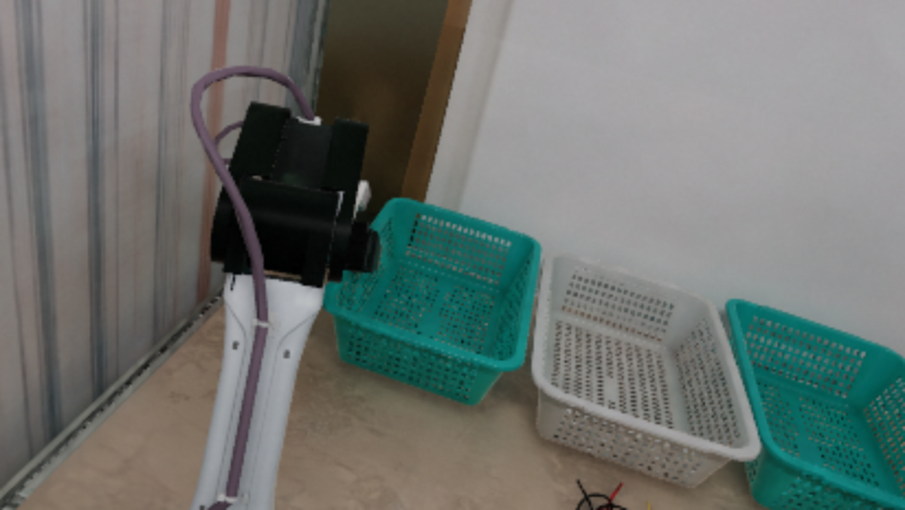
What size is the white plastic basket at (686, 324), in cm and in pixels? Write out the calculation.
Physical size ≈ 27.0 cm
Opposite edges: (532, 336), (751, 409)
Size in pixels = √((751 − 532)² + (409 − 336)²) = 231 px
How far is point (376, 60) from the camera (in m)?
2.53
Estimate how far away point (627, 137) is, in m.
1.05
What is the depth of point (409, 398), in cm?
81.4
